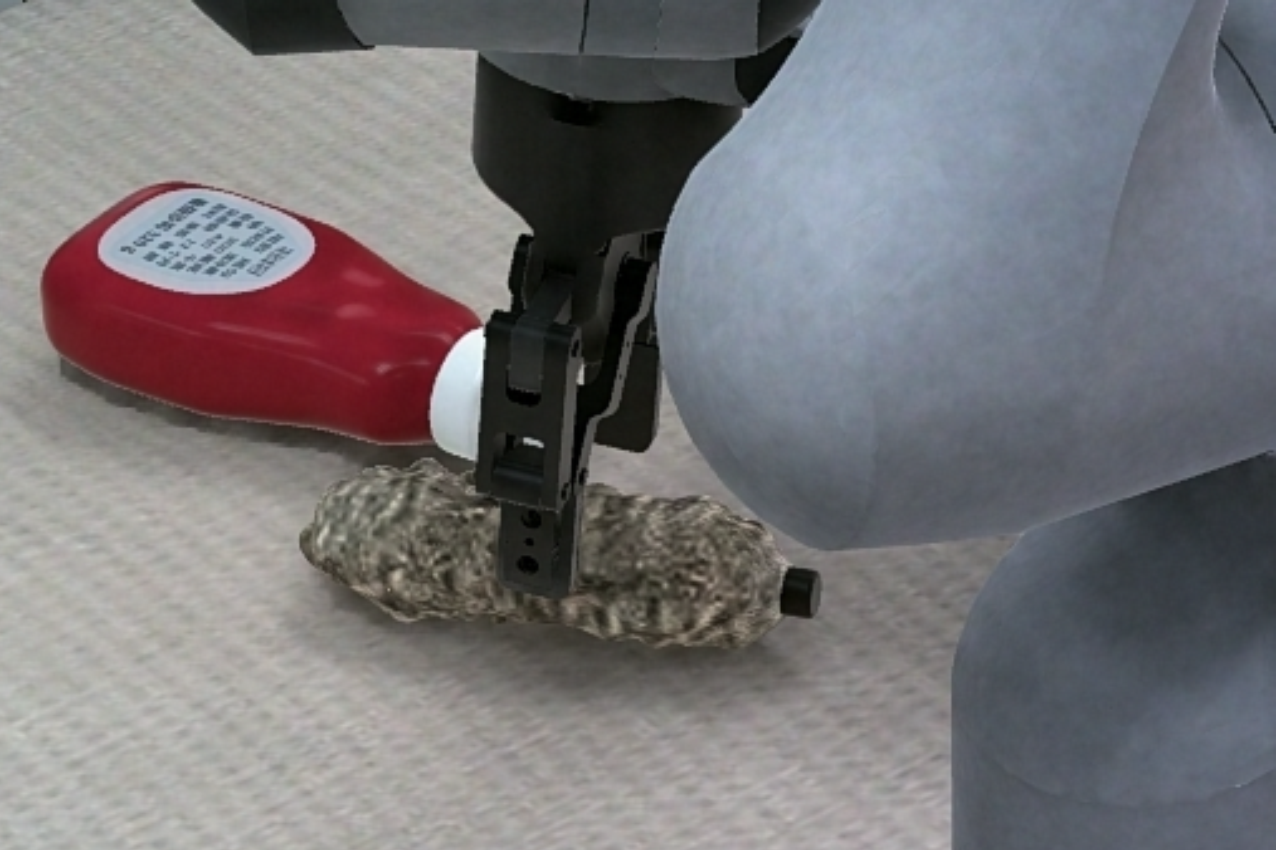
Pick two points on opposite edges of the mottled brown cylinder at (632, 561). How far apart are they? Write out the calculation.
Physical size ≈ 15.3 cm
Edges: (305, 529), (822, 581)
Size in the image = √((822 - 305)² + (581 - 529)²) = 520 px
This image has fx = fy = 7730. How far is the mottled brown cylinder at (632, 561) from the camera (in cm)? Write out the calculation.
Distance = focal length × physical size / size in the image = 7730 × 15.3 / 520 = 227.4 cm
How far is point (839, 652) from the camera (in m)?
2.236
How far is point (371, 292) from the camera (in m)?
2.334
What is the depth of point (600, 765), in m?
2.195
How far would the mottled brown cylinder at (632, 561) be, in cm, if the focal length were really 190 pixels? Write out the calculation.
Distance = focal length × physical size / size in the image = 190 × 15.3 / 520 = 5.6 cm
